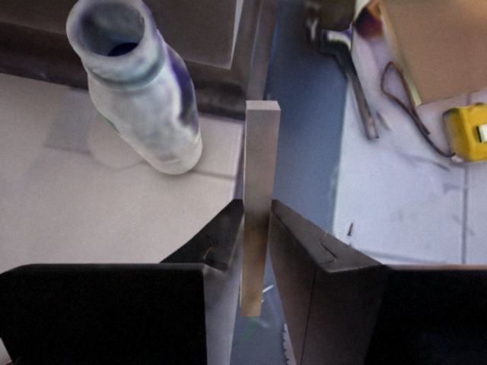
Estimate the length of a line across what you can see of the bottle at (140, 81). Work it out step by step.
Physical size ≈ 5.6 cm
Endpoints: (92, 101), (185, 64)
Size in the image = √((185 - 92)² + (101 - 64)²) = 100 px
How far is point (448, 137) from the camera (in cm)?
34.9
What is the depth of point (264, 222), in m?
0.103
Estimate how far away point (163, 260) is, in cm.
6.0
